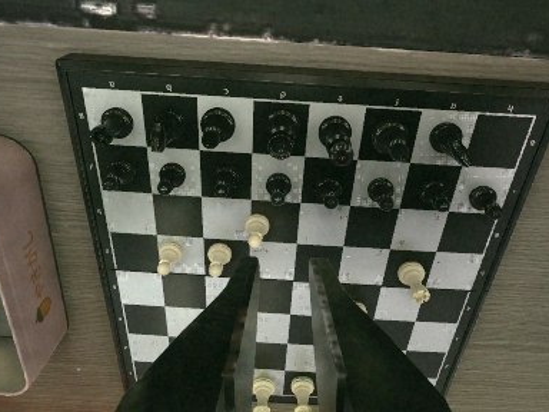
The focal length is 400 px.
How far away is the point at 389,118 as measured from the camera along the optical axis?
0.23 meters

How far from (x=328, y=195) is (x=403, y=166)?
1.99 inches

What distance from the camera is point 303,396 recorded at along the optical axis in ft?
1.07

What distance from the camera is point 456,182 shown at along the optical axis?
0.805 ft

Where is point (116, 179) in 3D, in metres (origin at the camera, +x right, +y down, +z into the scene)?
(-0.092, -0.015, 0.234)

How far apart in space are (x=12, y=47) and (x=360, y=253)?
0.25 metres

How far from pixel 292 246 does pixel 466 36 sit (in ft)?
0.53

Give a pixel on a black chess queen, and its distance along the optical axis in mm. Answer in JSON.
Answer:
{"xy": [283, 118], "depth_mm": 221}

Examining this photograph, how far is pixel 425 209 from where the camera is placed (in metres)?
0.26

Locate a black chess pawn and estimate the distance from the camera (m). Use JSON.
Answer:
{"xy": [330, 189], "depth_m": 0.239}

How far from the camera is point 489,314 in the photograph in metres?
0.32

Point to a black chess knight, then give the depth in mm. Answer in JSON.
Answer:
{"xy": [175, 126], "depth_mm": 225}

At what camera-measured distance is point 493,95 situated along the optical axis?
0.22 meters

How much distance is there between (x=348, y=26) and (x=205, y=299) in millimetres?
207

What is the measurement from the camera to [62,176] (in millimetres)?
274

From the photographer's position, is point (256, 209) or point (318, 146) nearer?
point (318, 146)

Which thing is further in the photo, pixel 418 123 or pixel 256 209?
pixel 256 209

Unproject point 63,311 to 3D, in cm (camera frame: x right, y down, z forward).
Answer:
(-17.2, 8.6, 32.9)

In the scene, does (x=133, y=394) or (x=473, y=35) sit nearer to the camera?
(x=133, y=394)

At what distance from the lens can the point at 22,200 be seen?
25.7 cm
